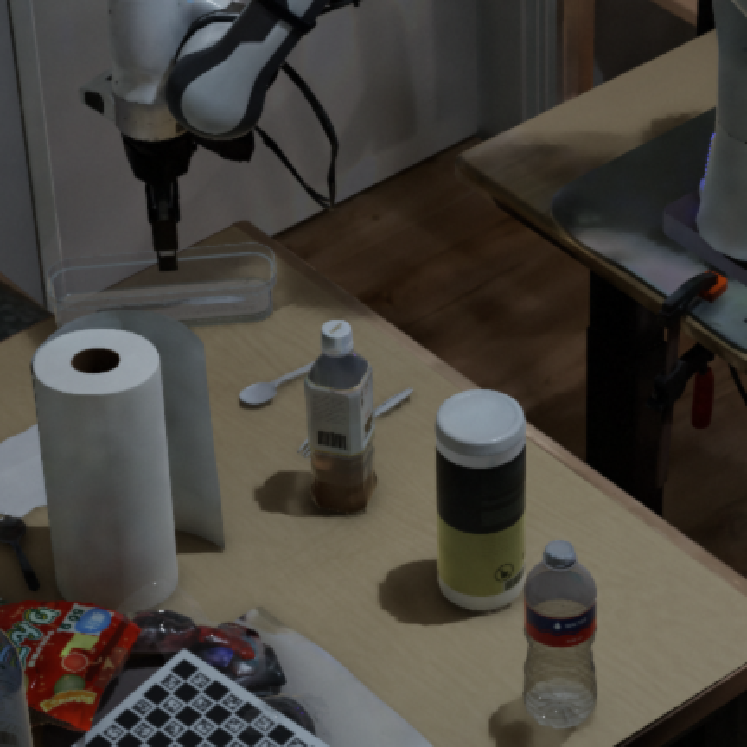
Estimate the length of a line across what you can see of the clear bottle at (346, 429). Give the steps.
Physical size ≈ 7.2 cm
Opposite edges: (307, 431), (375, 428)
Size in pixels = √((375 - 307)² + (431 - 428)²) = 68 px
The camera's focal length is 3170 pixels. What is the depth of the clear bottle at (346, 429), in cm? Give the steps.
Depth = focal length · physical size / size in pixels = 3170 · 7.2 / 68 = 335.6 cm
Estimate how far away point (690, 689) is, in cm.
298.1
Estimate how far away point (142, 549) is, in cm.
308.3
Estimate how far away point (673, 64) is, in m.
3.715
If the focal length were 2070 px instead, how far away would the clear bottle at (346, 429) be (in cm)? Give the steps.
Depth = focal length · physical size / size in pixels = 2070 · 7.2 / 68 = 219.2 cm
